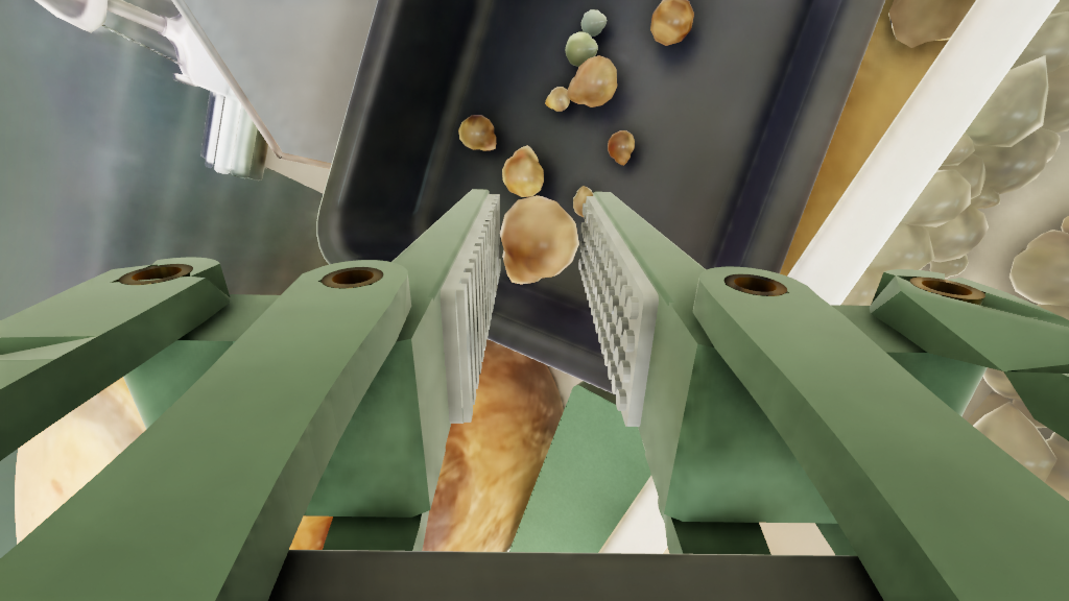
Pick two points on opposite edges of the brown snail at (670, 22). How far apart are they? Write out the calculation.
Physical size ≈ 2.0 cm
Endpoints: (651, 22), (692, 22)
Apparent size = 692 − 651 = 41 px
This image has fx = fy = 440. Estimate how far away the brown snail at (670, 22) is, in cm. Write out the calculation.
Distance from the camera = focal length × physical size ÷ apparent size = 440 × 2.0 ÷ 41 = 21.5 cm
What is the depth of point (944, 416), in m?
0.026
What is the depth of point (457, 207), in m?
0.097
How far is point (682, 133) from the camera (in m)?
0.233
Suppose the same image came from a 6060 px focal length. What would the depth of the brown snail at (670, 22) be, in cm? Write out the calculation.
Distance from the camera = focal length × physical size ÷ apparent size = 6060 × 2.0 ÷ 41 = 295.6 cm
